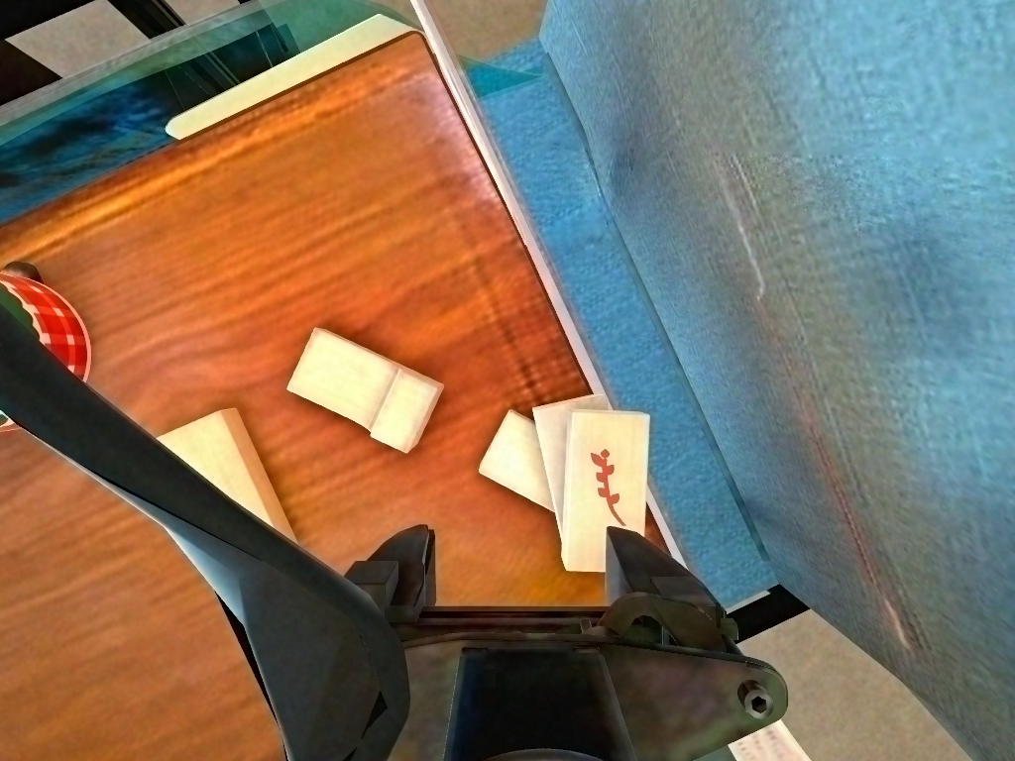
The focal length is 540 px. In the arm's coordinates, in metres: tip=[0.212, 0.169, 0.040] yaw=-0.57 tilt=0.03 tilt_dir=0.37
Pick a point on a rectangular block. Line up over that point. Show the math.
Rectangular block: pixel (611, 464)
Going straight down, the gripper lands at: (513, 504)
Gap right in the image ≈ 0.035 m
Gap up in the image ≈ 0.026 m
Image right, in the arm's axes = (cos(yaw), sin(yaw)) = (cos(-0.57), sin(-0.57)) = (0.842, -0.540)
Image up, in the arm's axes = (-sin(yaw), cos(yaw)) = (0.540, 0.842)
Move = gap right × image right + gap up × image up = 0.035 × (0.842, -0.540) + 0.026 × (0.540, 0.842) = (0.044, 0.003) m
New position = tip + move = (0.212, 0.169) + (0.044, 0.003) = (0.256, 0.172) m
Distance to move = √(0.044² + 0.003²) = 0.044 m
Lined up before the move (within 0.02 m)? 0.044 ≥ 0.02, so no
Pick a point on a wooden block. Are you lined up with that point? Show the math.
Wooden block: pixel (387, 390)
Going straight down, the gripper lands at: (513, 504)
Gap right in the image ≈ -0.054 m
Gap up in the image ≈ 0.052 m
Image right, in the arm's axes = (cos(yaw), sin(yaw)) = (cos(-0.57), sin(-0.57)) = (0.842, -0.540)
Image up, in the arm's axes = (-sin(yaw), cos(yaw)) = (0.540, 0.842)
Move = gap right × image right + gap up × image up = -0.054 × (0.842, -0.540) + 0.052 × (0.540, 0.842) = (-0.017, 0.073) m
New position = tip + move = (0.212, 0.169) + (-0.017, 0.073) = (0.195, 0.242) m
Distance to move = √((-0.017)² + 0.073²) = 0.075 m
Lined up (within 0.02 m)? 0.075 ≥ 0.02, so no
